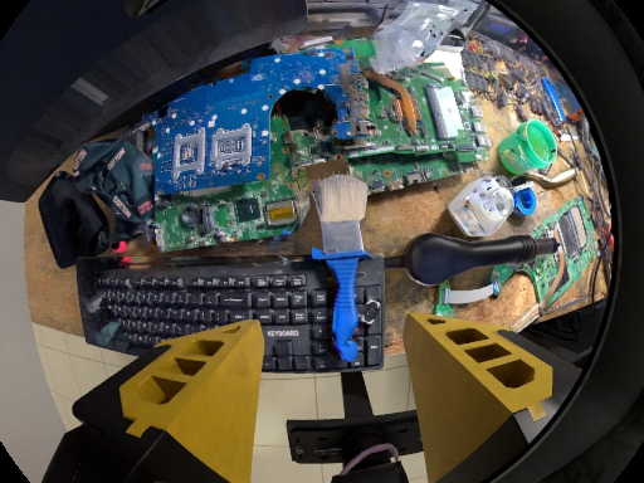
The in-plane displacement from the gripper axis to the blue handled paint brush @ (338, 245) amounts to 1.3 cm right and 4.7 cm down.
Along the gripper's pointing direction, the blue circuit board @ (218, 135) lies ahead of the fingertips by 21.6 cm.
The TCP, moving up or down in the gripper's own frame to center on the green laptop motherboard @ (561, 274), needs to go 9.7 cm down.
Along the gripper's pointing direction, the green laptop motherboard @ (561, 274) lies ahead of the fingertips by 16.1 cm.
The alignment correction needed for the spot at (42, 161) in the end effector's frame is 37.4 cm left and 8.5 cm up.
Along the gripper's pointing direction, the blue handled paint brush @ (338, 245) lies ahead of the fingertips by 16.7 cm.
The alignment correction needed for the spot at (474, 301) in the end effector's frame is 18.6 cm right and 11.7 cm down.
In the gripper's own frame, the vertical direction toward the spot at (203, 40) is up.
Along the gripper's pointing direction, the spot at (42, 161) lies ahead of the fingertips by 14.5 cm.
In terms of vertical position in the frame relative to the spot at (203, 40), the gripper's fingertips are further down.
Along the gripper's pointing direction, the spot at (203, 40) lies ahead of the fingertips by 17.6 cm.
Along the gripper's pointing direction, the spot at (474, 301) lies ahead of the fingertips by 15.1 cm.
